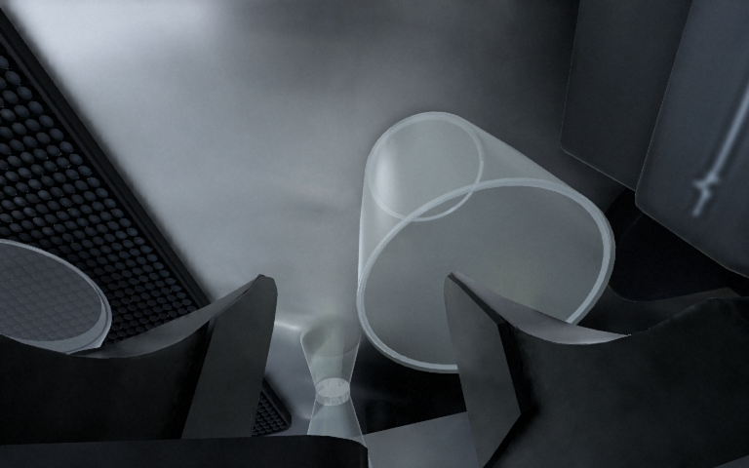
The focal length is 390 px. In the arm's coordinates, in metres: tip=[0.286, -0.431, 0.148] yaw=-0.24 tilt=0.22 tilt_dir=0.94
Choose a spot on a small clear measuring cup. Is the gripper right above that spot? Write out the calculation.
Small clear measuring cup: pixel (329, 358)
Going straight down, the gripper lands at: (345, 172)
Offset right in the picture ≈ -0.017 m
Offset up in the picture ≈ -0.119 m
Picture right, in the arm's axes = (cos(yaw), sin(yaw)) = (cos(-0.24), sin(-0.24)) = (0.971, -0.238)
Picture up, in the arm's axes = (-sin(yaw), cos(yaw)) = (0.238, 0.971)
Move = offset right * picture right + offset up * picture up = -0.017 * (0.971, -0.238) + (-0.119) * (0.238, 0.971) = (-0.045, -0.112) m
New position = tip + move = (0.286, -0.431) + (-0.045, -0.112) = (0.241, -0.543) m
Distance to move = sqrt((-0.045)^2 + (-0.112)^2) = 0.121 m
Lined up (within 0.02 m)? 0.121 >= 0.02, so no
